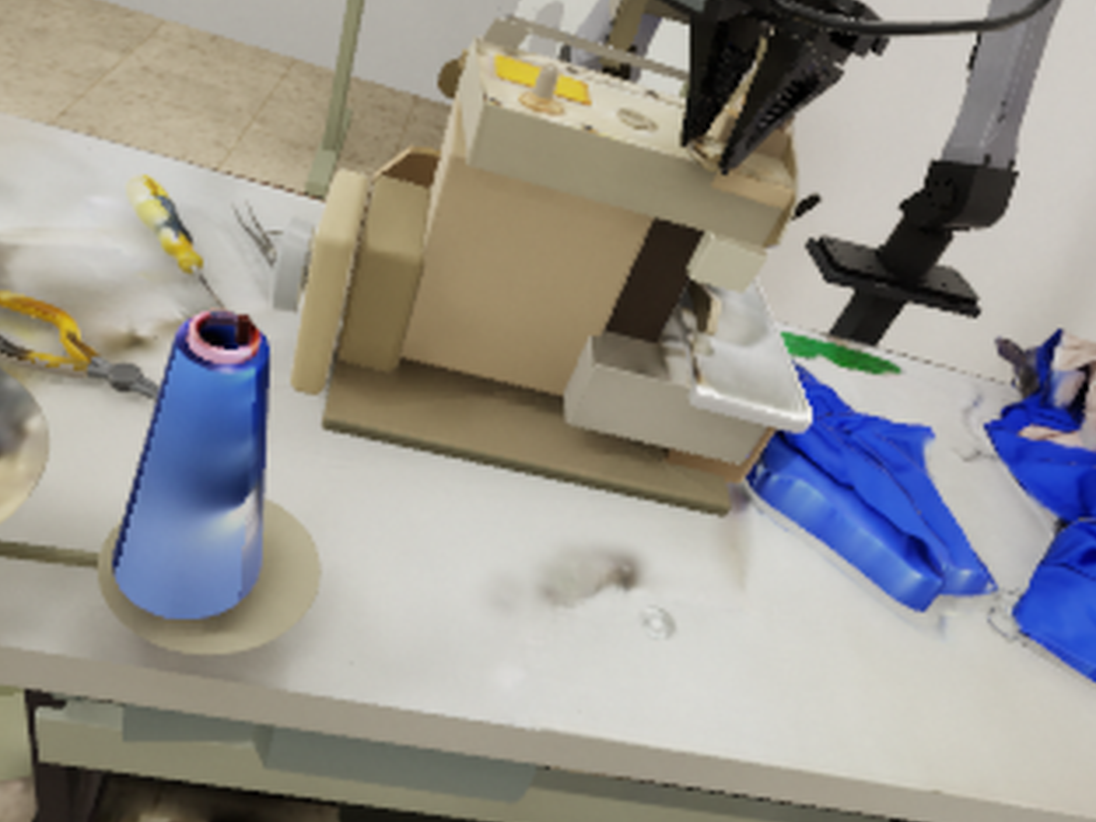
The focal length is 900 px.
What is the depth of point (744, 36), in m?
0.503
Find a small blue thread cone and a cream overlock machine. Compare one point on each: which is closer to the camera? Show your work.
Small blue thread cone: pixel (201, 470), depth ≈ 36.2 cm
Cream overlock machine: pixel (551, 187), depth ≈ 53.8 cm
Comparison: 36.2 < 53.8
Answer: small blue thread cone
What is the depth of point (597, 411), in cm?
61.9
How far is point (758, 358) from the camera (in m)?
0.649
